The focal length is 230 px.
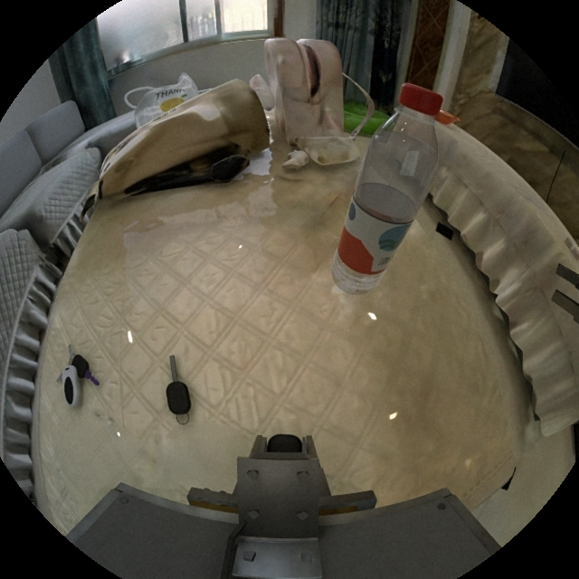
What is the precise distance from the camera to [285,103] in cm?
40.4

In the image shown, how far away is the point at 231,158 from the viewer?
1.303 feet

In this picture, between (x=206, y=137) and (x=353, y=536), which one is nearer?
(x=353, y=536)

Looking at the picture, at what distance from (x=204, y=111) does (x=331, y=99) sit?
0.284 meters

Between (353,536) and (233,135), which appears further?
(233,135)

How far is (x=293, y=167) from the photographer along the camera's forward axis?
431 mm

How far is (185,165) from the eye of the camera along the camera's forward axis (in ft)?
1.289

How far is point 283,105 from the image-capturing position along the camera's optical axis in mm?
414

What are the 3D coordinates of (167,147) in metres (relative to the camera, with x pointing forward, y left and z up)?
(0.356, 0.244, 0.284)

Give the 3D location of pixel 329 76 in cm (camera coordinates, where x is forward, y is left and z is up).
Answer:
(35.3, -9.0, 47.6)

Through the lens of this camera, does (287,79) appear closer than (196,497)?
No

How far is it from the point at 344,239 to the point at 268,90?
0.580 meters

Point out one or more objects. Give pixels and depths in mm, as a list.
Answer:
- black key fob (182, 396): 197 mm
- beige bag (161, 154): 356 mm
- plastic water bottle (389, 209): 160 mm

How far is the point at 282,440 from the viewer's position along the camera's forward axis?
14.5 cm

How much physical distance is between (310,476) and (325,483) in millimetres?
50

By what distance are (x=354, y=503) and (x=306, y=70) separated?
2.107 ft

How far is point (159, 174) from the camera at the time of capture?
383 mm

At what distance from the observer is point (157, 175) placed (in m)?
0.382
